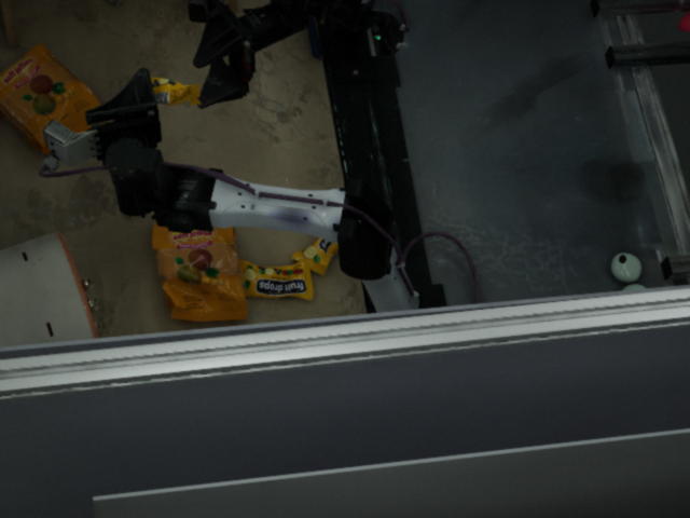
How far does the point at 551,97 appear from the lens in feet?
8.440

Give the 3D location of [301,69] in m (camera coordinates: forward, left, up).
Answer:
(2.537, 0.077, 0.333)

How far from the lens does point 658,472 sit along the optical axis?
1465 millimetres

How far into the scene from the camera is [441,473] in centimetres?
134.1

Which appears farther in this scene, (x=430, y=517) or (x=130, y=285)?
(x=130, y=285)

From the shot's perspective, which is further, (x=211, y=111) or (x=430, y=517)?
(x=211, y=111)

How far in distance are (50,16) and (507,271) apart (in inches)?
35.80

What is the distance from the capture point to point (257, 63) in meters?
2.532

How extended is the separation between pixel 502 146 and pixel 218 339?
131.1 cm

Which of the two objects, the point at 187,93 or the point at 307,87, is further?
the point at 307,87

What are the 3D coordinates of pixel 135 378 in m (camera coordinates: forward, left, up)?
(1.272, 0.185, -0.105)

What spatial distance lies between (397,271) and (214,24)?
44.9 centimetres

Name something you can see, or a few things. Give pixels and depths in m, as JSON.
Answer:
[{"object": "pale mint ovoid", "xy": [631, 269], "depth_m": 2.414}, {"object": "yellow candy bag", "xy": [319, 263], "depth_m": 2.357}]

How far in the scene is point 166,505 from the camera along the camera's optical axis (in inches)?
51.09

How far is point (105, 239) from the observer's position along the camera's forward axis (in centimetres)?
235.3

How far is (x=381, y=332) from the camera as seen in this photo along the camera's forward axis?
132.5 centimetres

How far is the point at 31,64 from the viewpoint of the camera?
238.8 centimetres

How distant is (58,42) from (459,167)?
0.727m
